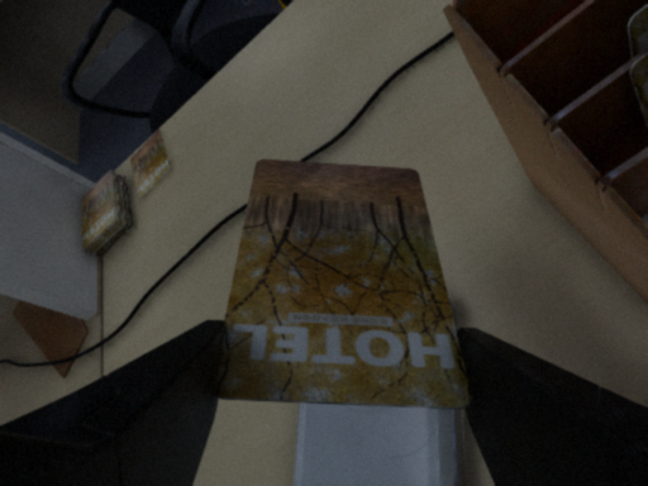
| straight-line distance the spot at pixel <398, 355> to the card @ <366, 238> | 0.038 metres |
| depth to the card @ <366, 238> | 0.132 metres |
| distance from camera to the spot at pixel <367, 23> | 0.417 metres |
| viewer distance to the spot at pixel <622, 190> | 0.153 metres |
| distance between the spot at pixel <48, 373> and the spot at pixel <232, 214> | 0.270 metres |
